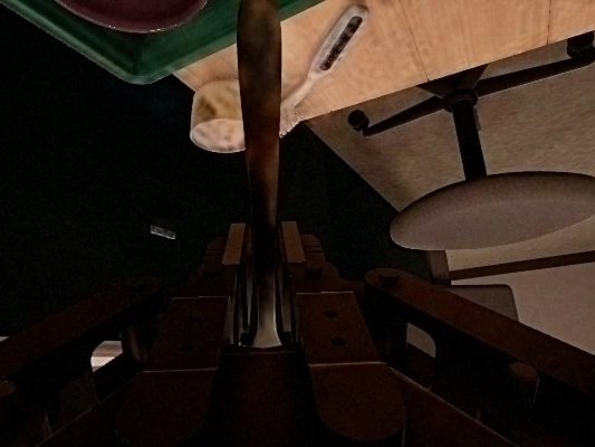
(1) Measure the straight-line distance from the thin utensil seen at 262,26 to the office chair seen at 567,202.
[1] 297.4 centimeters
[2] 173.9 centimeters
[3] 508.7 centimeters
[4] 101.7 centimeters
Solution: 4
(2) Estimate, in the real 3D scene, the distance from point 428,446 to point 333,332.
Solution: 2.4 centimeters
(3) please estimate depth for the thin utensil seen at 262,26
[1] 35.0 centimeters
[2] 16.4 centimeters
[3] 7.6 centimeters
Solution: 2
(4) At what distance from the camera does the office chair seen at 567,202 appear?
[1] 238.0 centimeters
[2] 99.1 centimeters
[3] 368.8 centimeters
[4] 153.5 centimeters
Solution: 2
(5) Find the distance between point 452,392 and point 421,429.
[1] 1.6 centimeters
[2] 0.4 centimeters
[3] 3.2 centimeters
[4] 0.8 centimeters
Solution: 3
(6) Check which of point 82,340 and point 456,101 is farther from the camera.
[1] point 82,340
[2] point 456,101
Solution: 2
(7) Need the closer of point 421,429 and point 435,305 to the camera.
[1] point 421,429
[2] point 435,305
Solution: 1
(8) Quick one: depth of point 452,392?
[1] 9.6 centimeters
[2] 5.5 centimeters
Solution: 1
